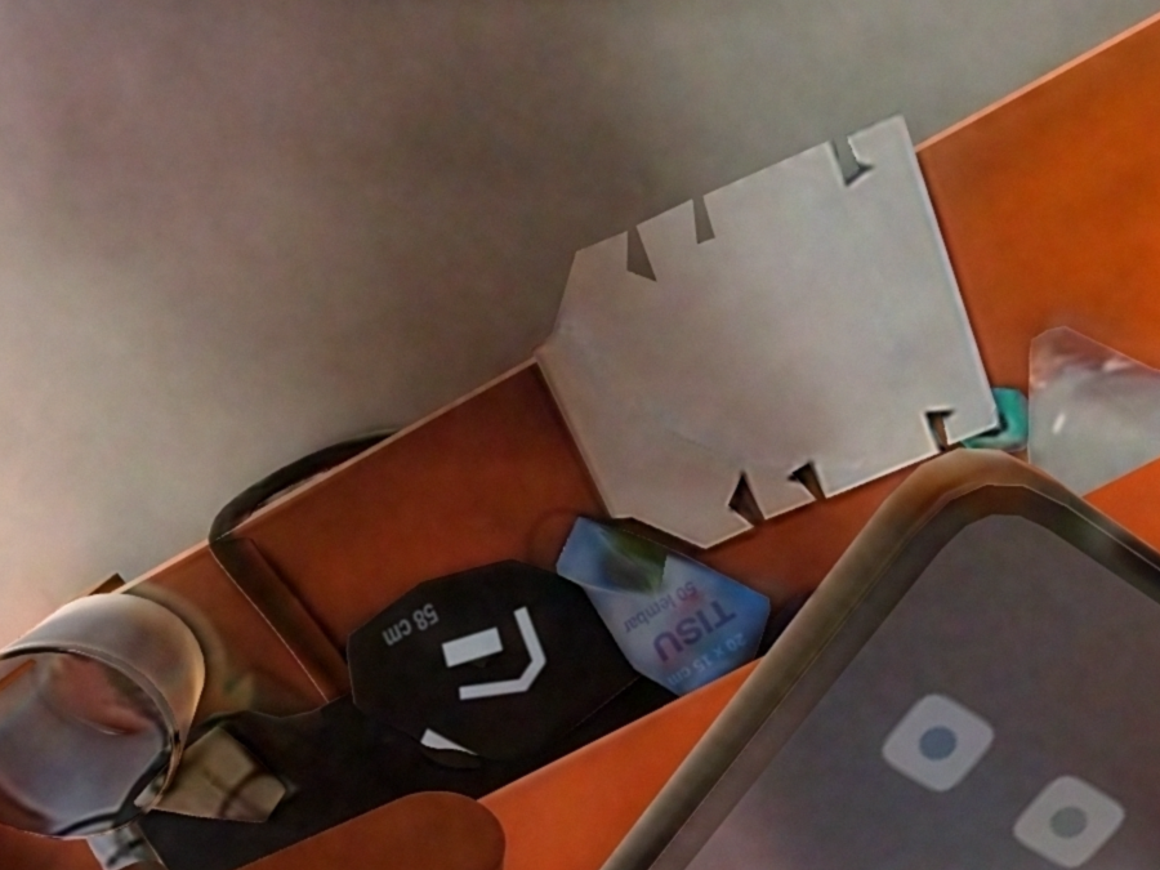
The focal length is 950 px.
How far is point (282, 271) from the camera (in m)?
0.931
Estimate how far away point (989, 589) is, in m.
0.089
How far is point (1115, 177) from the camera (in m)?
0.797
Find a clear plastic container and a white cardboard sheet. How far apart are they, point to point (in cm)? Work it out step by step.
Clear plastic container: pixel (97, 721), depth: about 88.4 cm
White cardboard sheet: pixel (874, 317), depth: about 81.3 cm
Offset across the image: about 79.8 cm
Depth offset = 88.4 - 81.3 = 7.1 cm
Distance = sqrt(offset across the image^2 + depth offset^2) = sqrt(79.8^2 + 7.1^2) = 80.1 cm
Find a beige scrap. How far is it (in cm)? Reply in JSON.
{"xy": [230, 785], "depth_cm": 79.5}
